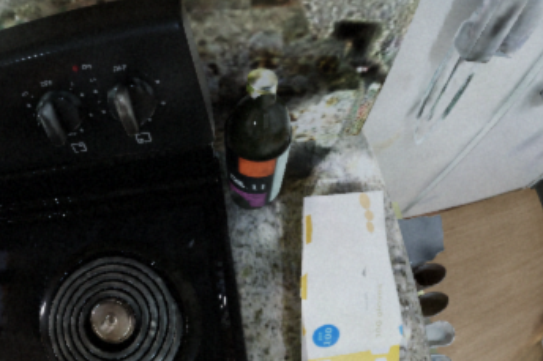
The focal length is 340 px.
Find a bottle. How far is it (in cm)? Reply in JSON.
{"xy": [264, 141], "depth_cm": 38.1}
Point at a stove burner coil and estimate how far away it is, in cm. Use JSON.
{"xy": [109, 325], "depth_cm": 38.9}
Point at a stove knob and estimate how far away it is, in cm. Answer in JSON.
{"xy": [131, 93], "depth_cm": 28.9}
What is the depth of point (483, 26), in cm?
35.2
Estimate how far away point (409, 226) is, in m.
0.752
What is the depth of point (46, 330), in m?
0.390
